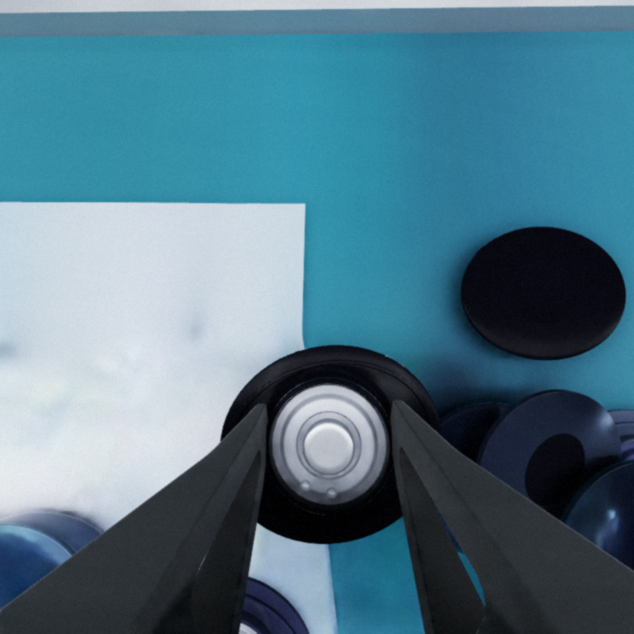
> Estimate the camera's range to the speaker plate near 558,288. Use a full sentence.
The depth of the speaker plate near 558,288 is 16.3 centimetres.
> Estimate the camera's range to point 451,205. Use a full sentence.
The depth of point 451,205 is 18.5 centimetres.
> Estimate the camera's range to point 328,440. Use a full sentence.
The depth of point 328,440 is 10.7 centimetres.
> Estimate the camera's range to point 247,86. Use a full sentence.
The depth of point 247,86 is 19.9 centimetres.
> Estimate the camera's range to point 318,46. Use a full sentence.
The depth of point 318,46 is 20.2 centimetres.
